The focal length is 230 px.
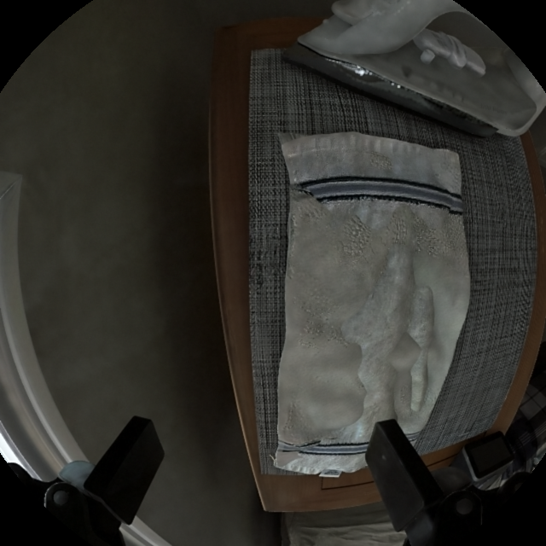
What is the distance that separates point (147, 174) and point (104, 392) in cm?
19.8

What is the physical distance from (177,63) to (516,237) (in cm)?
47.6

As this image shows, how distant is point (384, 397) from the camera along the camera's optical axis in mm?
154

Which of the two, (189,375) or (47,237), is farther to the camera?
(189,375)

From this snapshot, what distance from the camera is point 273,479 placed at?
18.8 cm

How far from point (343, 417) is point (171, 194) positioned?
292 millimetres

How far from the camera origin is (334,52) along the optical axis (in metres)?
0.108

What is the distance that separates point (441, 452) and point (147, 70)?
0.584 metres

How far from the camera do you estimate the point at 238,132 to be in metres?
0.153

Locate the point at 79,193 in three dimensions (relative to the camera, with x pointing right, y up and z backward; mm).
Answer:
(-130, 54, -106)

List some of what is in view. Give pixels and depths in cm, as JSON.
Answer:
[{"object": "white striped cloth towel", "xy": [403, 248], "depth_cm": 14.2}]

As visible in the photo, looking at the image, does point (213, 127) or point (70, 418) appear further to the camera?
point (213, 127)

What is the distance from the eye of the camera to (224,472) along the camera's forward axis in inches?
11.55

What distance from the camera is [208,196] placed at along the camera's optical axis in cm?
36.3

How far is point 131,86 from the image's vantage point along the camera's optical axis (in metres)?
0.132

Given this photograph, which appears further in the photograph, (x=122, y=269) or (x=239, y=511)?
(x=239, y=511)

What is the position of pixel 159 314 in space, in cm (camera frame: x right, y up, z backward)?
(-11.5, -4.2, -20.8)

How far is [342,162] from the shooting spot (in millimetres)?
141
